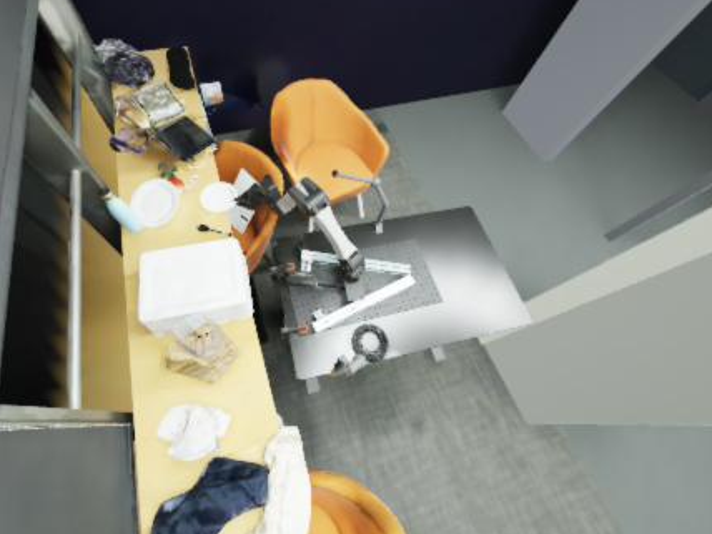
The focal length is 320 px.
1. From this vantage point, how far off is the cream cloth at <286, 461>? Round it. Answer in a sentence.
It's roughly 106 cm from the lens.
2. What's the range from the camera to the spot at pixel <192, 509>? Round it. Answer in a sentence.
That's 95 cm.
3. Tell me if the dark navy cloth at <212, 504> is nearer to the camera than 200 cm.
yes
